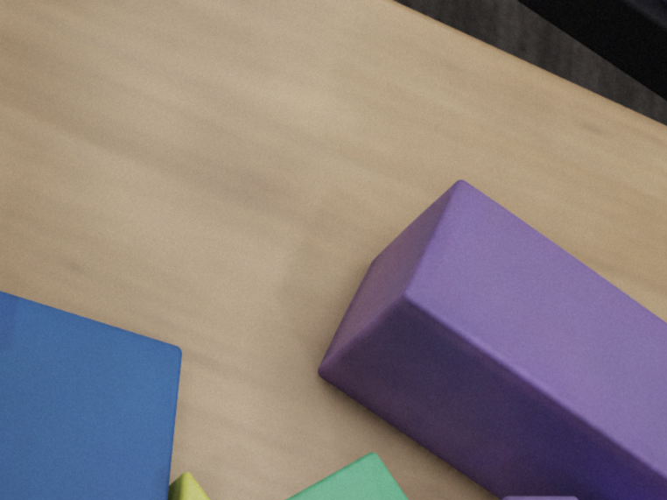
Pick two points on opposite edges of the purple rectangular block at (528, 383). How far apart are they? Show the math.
Real size ~ 5.3 cm
Edge pixels: (466, 476), (602, 276)
Apparent size = sqrt((602 - 466)**2 + (476 - 276)**2) = 242 px
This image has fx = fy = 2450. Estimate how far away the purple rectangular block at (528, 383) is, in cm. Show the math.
Distance from the camera = focal length * real size / apparent size = 2450 * 5.3 / 242 = 53.7 cm
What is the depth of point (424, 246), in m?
0.513
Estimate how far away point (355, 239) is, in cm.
55.4
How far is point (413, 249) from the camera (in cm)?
52.1
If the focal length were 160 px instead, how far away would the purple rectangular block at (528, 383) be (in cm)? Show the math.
Distance from the camera = focal length * real size / apparent size = 160 * 5.3 / 242 = 3.5 cm
